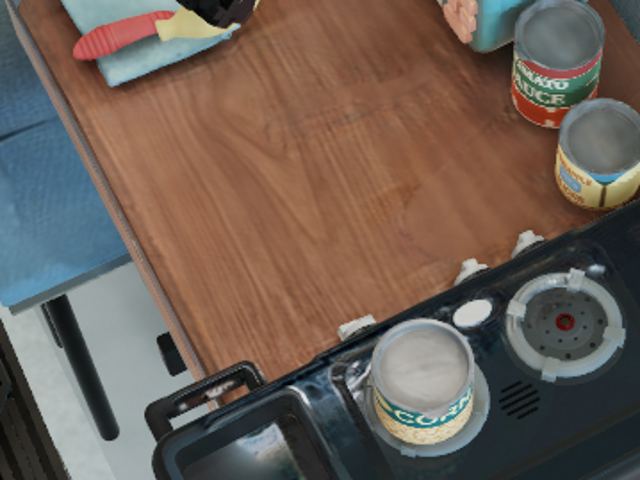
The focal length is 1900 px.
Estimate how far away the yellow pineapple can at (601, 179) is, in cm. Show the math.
True size: about 6.3 cm
Endpoints: (554, 171), (638, 186)
Size in the image = sqrt((638 - 554)^2 + (186 - 171)^2) = 85 px
Depth = focal length * true size / size in the image = 1900 * 6.3 / 85 = 140.8 cm
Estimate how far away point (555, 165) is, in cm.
142.7
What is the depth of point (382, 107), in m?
1.442
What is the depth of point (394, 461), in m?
1.271
